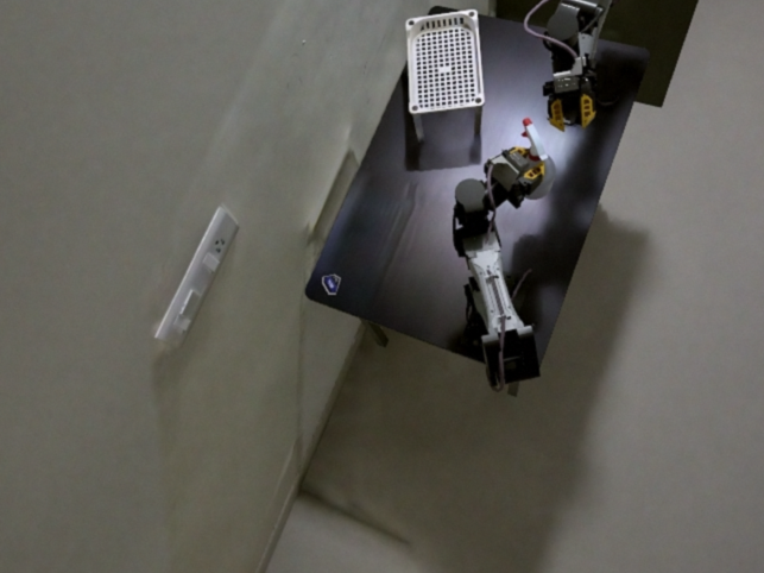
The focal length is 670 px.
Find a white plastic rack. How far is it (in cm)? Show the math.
Position in the image: (412, 32)
Edges: (408, 79), (482, 73)
Size in pixels = √((482 - 408)² + (79 - 73)²) = 74 px
Actual size ≈ 18.0 cm
Distance = focal length × actual size / size in pixels = 670 × 18.0 / 74 = 163.0 cm
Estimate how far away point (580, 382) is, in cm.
217.3
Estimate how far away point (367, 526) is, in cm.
217.1
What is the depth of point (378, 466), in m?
2.222
